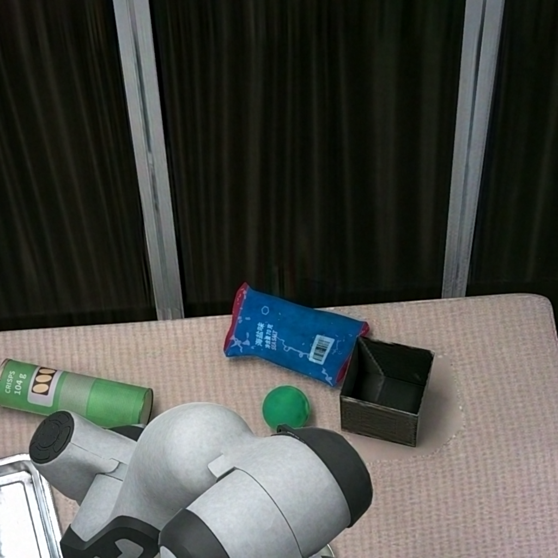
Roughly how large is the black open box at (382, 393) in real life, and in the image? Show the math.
Actual size ~ 13.4 cm
Endpoints: (374, 437), (393, 342)
Size in the image = sqrt((393 - 374)**2 + (437 - 342)**2) = 97 px
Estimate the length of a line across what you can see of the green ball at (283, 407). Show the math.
Actual size ~ 6.5 cm
Endpoints: (262, 411), (309, 403)
Size in the image = sqrt((309 - 262)**2 + (411 - 403)**2) = 48 px
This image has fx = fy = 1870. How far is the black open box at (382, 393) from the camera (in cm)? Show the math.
Depth = focal length * actual size / size in the image = 1870 * 13.4 / 97 = 258.3 cm
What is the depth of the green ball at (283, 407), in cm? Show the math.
Depth = focal length * actual size / size in the image = 1870 * 6.5 / 48 = 253.2 cm
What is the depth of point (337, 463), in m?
1.768
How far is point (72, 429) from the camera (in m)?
2.133
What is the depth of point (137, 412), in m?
2.537
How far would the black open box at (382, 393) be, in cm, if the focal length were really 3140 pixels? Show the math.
Depth = focal length * actual size / size in the image = 3140 * 13.4 / 97 = 433.8 cm
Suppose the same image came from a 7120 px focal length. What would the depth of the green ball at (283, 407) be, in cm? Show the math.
Depth = focal length * actual size / size in the image = 7120 * 6.5 / 48 = 964.2 cm
